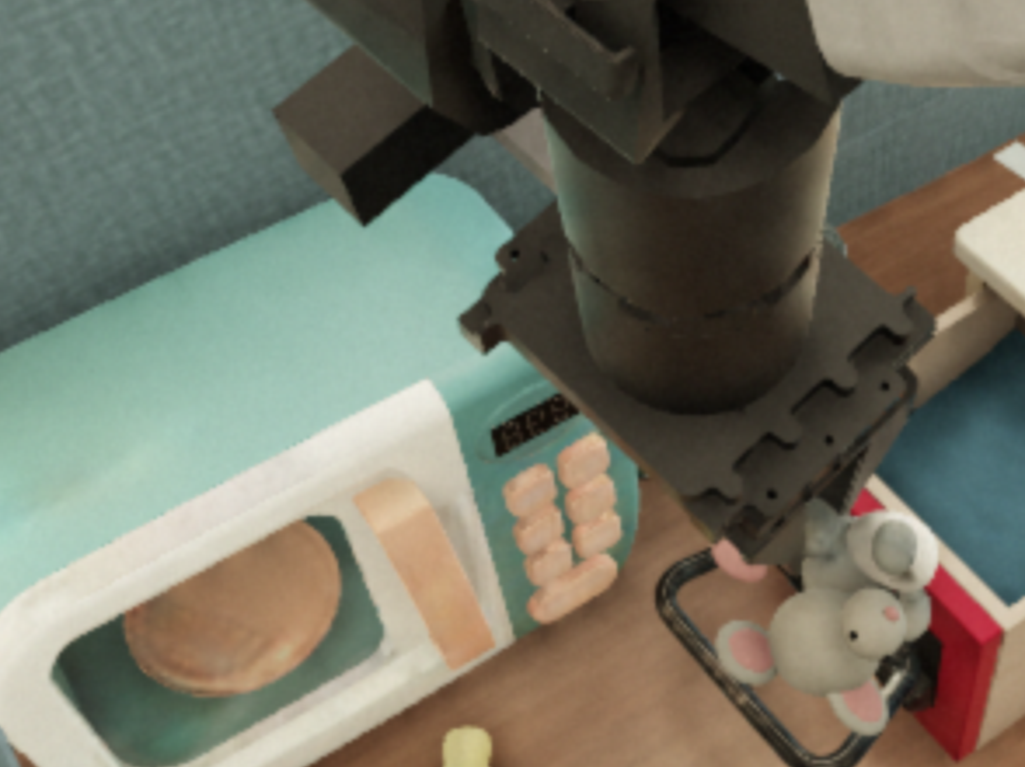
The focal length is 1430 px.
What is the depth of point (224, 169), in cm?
46.6
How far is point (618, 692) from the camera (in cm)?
53.6
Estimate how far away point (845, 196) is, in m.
0.662
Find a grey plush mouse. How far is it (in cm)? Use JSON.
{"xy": [838, 594], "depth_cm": 41.0}
